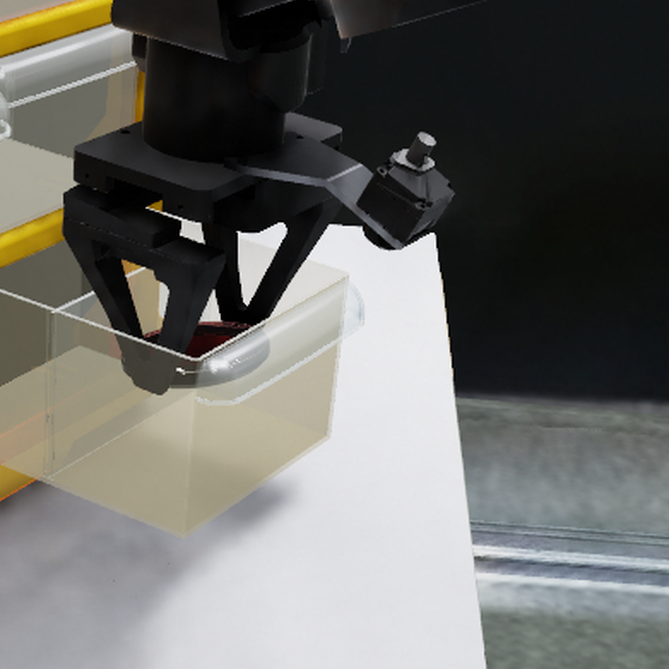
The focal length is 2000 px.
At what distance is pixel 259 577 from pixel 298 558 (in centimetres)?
2.3

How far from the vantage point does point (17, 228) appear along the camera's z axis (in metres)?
0.853

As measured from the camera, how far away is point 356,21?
0.467m

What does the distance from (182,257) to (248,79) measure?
2.87 inches

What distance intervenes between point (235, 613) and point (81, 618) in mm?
62

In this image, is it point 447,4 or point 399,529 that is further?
point 399,529

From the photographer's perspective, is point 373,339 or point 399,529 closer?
point 399,529

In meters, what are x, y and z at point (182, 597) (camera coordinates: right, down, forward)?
(-0.062, 0.107, 0.824)

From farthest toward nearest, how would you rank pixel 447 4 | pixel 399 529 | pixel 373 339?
pixel 373 339 → pixel 399 529 → pixel 447 4

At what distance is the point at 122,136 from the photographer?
0.796 metres

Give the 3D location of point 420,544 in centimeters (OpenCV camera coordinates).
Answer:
(3.7, 9.2, 87.7)

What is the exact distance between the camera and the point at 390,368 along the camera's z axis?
3.390 feet

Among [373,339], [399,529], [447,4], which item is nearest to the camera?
[447,4]

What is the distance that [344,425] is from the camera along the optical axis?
3.191 ft

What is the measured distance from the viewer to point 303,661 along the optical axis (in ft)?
2.593

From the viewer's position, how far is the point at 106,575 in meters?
0.835

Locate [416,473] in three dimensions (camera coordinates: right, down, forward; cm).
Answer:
(3.8, 6.4, 93.5)

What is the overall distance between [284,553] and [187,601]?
0.187ft

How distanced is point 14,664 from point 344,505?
0.613 ft

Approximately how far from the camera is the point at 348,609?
826mm

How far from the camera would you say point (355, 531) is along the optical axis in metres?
0.883

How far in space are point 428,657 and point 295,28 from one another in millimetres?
254
